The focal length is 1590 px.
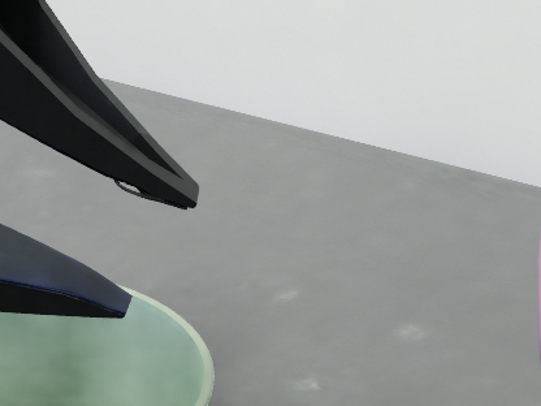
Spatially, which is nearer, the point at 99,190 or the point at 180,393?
the point at 180,393

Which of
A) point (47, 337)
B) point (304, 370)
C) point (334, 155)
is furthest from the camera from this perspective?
point (334, 155)

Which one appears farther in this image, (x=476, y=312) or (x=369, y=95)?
(x=369, y=95)

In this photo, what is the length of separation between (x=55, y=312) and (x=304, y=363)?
0.305 metres

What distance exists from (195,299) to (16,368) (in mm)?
151

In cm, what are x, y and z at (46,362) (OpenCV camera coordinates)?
(-8.4, 6.0, 59.4)

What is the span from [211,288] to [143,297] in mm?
171

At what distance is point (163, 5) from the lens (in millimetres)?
972

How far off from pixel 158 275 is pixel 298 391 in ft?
0.394

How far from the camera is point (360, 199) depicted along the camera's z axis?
2.784 ft

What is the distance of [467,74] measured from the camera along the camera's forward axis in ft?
2.910

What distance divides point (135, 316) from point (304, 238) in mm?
234

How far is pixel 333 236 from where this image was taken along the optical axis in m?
0.804

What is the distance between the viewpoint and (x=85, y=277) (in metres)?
0.397

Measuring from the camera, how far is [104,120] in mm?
384

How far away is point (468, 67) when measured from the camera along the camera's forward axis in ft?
2.903

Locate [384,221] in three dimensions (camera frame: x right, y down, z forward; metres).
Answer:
(0.059, 0.010, 0.824)

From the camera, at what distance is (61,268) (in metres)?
0.396

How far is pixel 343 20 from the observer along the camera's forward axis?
914mm

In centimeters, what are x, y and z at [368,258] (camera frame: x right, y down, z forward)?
(4.8, 2.7, 78.3)

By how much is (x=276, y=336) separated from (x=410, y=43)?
25.6 centimetres

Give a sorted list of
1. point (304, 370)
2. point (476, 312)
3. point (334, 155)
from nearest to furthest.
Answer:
1. point (304, 370)
2. point (476, 312)
3. point (334, 155)

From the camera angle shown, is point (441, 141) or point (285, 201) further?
point (441, 141)
